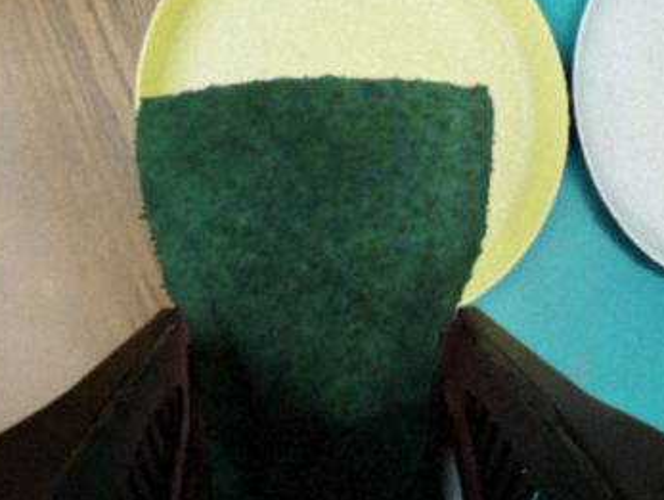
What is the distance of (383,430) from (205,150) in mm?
48

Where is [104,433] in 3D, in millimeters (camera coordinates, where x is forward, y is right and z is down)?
(61, -24, 20)

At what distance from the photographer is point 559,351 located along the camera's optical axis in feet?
0.934

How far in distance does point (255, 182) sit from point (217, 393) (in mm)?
31

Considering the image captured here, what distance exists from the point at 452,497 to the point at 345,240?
5.0 centimetres

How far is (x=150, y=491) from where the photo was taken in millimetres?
85

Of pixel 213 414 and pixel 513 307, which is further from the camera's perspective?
pixel 513 307

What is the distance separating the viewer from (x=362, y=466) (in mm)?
89

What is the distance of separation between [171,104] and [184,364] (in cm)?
4.0

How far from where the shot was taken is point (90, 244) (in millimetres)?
272

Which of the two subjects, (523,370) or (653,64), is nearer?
(523,370)

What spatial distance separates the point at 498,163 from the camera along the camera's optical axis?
270 millimetres

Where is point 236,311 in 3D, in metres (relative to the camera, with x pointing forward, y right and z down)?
(0.087, -0.014, 0.009)

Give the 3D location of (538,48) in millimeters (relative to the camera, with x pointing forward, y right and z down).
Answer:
(258, 95, -90)

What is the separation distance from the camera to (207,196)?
8.5 centimetres

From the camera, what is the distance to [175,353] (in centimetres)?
8.8

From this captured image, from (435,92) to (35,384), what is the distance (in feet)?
0.876

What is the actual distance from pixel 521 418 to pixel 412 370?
2.3cm

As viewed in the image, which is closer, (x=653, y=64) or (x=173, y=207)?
(x=173, y=207)

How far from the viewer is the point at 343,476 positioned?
89 millimetres

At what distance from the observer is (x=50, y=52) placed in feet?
0.858
